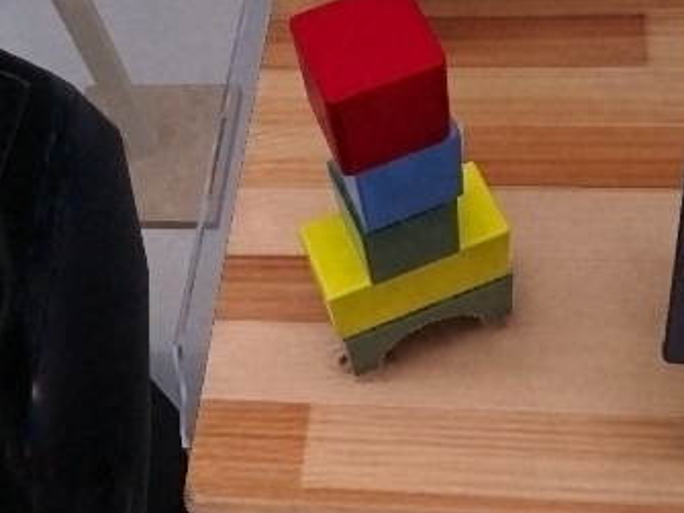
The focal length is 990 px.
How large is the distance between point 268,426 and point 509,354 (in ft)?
0.287

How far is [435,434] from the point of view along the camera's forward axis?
1.098 feet

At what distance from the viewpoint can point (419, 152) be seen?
9.85 inches

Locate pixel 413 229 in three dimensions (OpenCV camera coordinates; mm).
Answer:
(20, -7, 279)

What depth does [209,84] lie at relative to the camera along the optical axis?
3.665ft

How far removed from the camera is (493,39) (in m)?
0.417

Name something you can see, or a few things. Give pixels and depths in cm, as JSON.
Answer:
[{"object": "green arch", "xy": [476, 303], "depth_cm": 33.3}, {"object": "green block", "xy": [388, 262], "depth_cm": 28.8}, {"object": "yellow block", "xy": [382, 303], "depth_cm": 31.1}, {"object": "red block", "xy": [382, 62], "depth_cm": 22.6}, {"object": "blue block", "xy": [380, 195], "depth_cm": 26.0}]

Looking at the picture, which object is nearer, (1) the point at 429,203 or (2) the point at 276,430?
(1) the point at 429,203

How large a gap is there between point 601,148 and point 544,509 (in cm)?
14.4

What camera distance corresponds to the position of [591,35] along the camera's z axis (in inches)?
16.20

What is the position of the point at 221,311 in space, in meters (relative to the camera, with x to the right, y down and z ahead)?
(-0.045, 0.020, 0.370)

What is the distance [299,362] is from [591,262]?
11.2 centimetres

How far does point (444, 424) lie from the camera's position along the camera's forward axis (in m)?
0.336

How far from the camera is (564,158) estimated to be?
383mm

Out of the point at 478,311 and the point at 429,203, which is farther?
the point at 478,311

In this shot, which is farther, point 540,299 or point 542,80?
point 542,80

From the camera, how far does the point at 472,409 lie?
1.106ft
